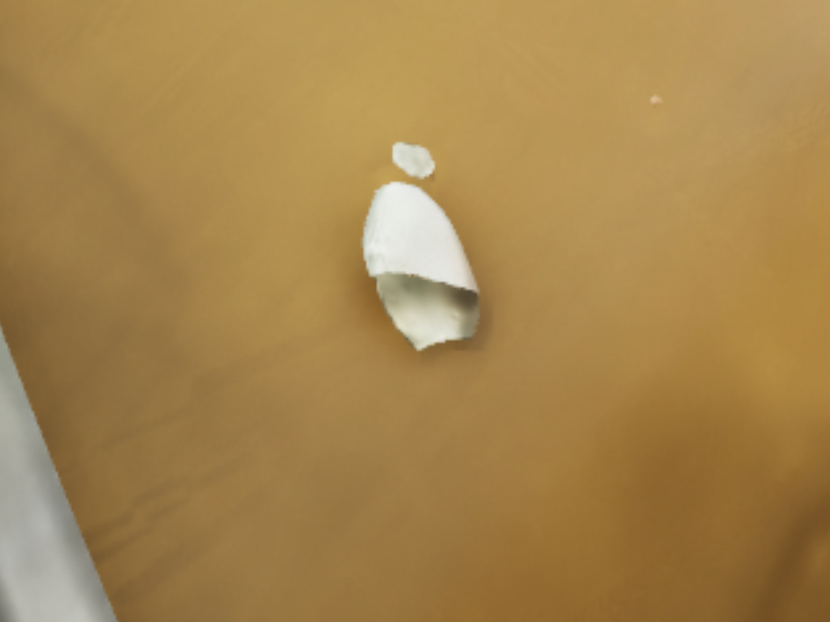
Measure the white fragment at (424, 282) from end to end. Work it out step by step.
Real size ≈ 2.0 cm
Edge pixels: (385, 184), (447, 339)
Size in the image = √((447 − 385)² + (339 − 184)²) = 167 px
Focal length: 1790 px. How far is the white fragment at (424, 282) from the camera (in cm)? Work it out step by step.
Depth = focal length × real size ÷ size in the image = 1790 × 2.0 ÷ 167 = 21.4 cm
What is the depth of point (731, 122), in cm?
25.0
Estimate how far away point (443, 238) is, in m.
0.21
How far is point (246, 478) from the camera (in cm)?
19.4
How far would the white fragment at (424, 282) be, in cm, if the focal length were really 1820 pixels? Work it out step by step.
Depth = focal length × real size ÷ size in the image = 1820 × 2.0 ÷ 167 = 21.8 cm
